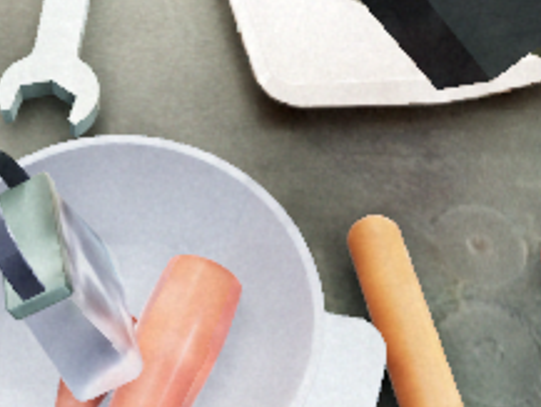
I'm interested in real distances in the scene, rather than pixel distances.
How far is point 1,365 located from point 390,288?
0.139 m

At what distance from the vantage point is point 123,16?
0.343 m

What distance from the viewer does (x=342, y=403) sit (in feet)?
0.673

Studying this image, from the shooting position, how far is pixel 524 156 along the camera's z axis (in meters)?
0.336

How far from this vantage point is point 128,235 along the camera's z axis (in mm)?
265

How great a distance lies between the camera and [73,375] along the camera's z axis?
8.16 inches

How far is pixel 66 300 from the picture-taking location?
19.2 centimetres

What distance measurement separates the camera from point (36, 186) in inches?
8.63

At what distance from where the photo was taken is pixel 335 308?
11.05 inches

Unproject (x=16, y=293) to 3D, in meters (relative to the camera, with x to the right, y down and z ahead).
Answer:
(-0.070, 0.025, 0.188)

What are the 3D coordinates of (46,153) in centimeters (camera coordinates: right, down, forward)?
(-7.4, -1.6, 23.0)

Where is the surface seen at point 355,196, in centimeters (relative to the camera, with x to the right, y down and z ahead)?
(3.2, -0.2, 31.0)

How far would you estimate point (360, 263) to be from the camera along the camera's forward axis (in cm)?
27.8
